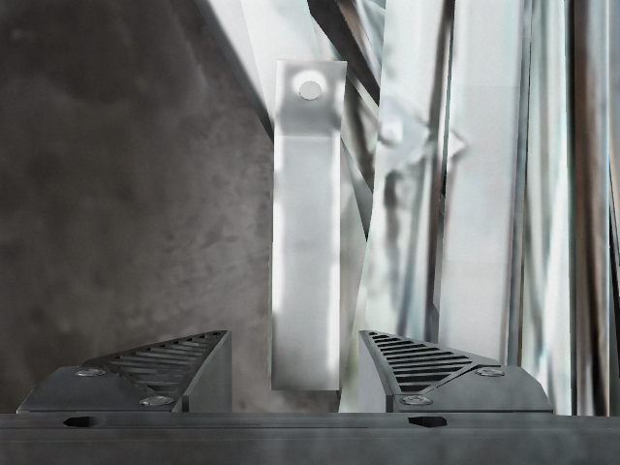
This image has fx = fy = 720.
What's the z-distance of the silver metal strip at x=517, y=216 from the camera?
That's 0.196 m.

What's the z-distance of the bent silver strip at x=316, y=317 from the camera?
That's 0.196 m.

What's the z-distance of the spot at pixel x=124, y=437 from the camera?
That's 0.047 m.

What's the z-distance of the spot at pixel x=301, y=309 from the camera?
That's 0.196 m.

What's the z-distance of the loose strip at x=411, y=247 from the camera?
That's 0.201 m.

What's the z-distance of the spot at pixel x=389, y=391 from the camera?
That's 0.123 m.

